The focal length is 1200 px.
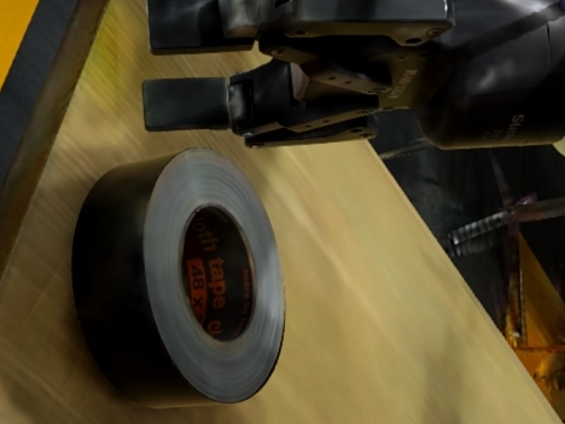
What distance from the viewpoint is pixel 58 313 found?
2.068 feet

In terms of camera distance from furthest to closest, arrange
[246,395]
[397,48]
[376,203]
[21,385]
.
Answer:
1. [376,203]
2. [246,395]
3. [21,385]
4. [397,48]

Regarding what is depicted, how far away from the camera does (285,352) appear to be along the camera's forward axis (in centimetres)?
83.0

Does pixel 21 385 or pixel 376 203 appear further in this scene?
pixel 376 203

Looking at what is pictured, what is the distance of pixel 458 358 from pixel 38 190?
0.561 metres

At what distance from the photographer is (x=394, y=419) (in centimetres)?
96.0

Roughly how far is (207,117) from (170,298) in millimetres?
155

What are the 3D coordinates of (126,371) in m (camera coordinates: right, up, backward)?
(-0.085, -0.086, -0.645)

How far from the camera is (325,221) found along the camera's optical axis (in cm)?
91.3

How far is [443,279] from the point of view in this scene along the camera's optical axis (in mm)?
1094

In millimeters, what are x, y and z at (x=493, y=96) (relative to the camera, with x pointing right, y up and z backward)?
(78, 43, -454)

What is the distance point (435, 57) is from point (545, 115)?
49 millimetres

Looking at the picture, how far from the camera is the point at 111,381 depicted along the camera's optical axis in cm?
65.5

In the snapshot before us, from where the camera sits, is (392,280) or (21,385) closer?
(21,385)

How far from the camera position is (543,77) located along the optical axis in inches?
17.88

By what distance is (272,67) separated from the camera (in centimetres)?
50.9
